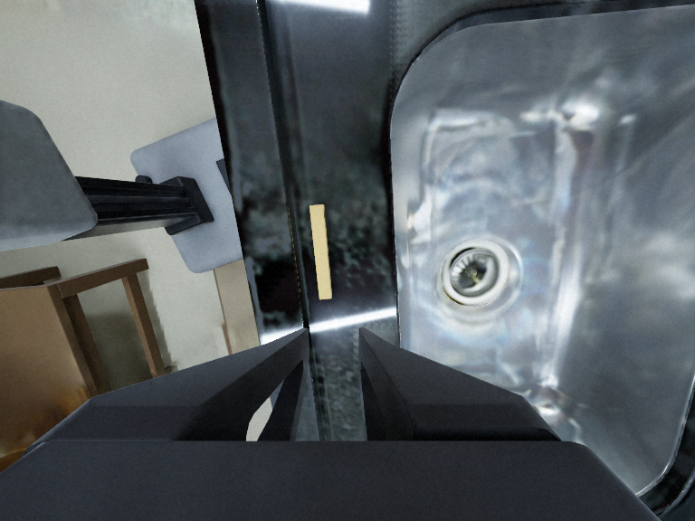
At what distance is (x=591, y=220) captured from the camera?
1.162 feet

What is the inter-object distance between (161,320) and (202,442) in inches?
57.59

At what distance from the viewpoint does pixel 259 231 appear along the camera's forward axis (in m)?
0.189

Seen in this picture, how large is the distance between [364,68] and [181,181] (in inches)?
31.50

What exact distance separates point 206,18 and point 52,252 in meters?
1.543

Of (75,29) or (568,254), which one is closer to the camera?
(568,254)

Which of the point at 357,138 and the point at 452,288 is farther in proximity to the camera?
the point at 452,288

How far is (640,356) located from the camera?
320 mm

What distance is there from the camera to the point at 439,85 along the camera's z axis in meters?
0.286

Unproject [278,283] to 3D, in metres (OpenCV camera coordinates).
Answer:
(-0.056, 0.019, 0.199)

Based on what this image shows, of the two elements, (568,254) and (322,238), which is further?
(568,254)

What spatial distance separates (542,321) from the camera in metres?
0.407

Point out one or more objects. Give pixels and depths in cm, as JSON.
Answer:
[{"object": "clothespin", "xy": [318, 215], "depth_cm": 19.1}]

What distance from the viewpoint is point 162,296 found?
1.146 meters

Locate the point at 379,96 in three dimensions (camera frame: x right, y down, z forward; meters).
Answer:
(0.024, -0.124, 0.186)

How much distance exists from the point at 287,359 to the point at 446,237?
1.164 feet

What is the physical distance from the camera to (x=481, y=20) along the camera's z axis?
7.24 inches

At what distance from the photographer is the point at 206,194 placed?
859 mm
